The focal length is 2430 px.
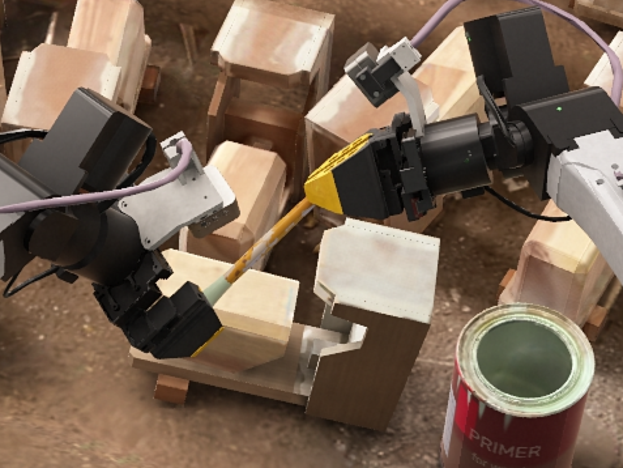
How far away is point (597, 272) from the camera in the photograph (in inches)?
88.77

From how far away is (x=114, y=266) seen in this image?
1.82 metres

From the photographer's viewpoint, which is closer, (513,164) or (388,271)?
(513,164)

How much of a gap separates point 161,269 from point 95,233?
0.06m

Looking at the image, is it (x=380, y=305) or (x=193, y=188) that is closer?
(x=193, y=188)

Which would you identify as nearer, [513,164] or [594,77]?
[513,164]

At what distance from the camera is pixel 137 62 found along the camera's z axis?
2387mm

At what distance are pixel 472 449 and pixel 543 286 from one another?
7.63 inches

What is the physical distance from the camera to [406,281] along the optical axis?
6.861ft

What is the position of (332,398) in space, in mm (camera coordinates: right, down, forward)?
(19, 146, 2166)

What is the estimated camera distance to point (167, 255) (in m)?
2.16

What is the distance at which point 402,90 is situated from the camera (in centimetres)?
186.6

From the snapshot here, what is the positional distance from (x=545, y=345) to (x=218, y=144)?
40.0 cm

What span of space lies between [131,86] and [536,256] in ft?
1.46

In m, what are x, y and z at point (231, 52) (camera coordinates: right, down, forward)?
(-0.073, -0.167, 2.241)

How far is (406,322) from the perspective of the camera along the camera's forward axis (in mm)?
2070

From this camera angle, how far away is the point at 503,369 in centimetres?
218.0
